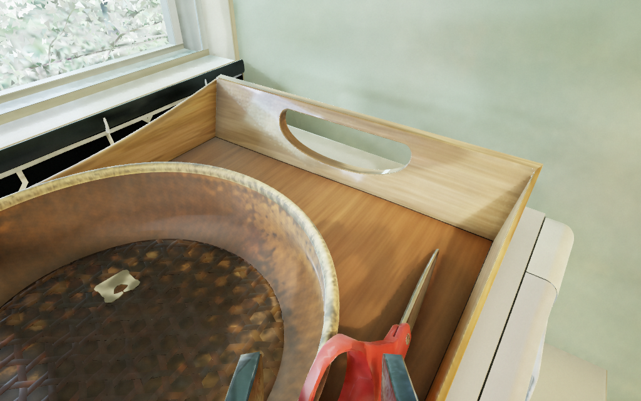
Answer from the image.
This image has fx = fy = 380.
Q1. Is the point at [626, 89] located more distant from the camera compared to the bread tag near [107, 295]?
A1. Yes.

Q2. Is the point at [452, 309] located more distant from the camera compared to the point at [30, 185]?
A2. No.

Q3. Is the point at [533, 215] located more distant from the camera compared to the point at [220, 283]?
A3. Yes.

Q4. Checking: how far is the point at [127, 186] from my camera right now? Give it in cm.
A4. 29.3 cm.

